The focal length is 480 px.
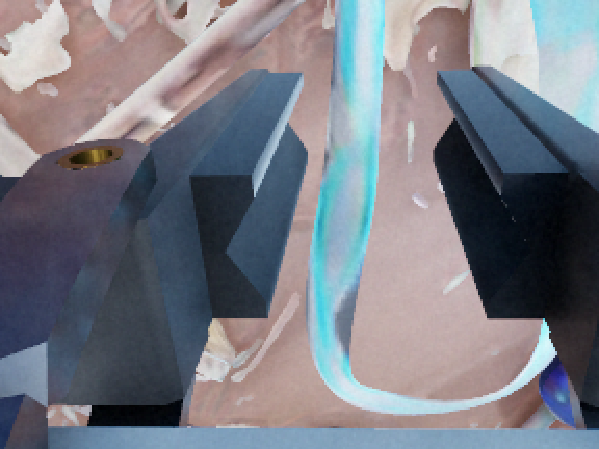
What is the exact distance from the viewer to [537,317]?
6.3 centimetres

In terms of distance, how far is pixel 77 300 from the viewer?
33 millimetres

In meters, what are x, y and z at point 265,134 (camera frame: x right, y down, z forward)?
(-0.004, -0.014, 0.070)

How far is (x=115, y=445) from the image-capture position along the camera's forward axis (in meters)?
0.03

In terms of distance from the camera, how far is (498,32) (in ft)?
0.51

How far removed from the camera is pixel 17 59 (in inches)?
7.32

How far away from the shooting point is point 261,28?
11.6 centimetres

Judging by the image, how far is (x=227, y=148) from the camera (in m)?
0.07

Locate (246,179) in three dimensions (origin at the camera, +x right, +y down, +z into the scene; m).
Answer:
(-0.006, -0.006, 0.058)

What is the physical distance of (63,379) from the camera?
30mm
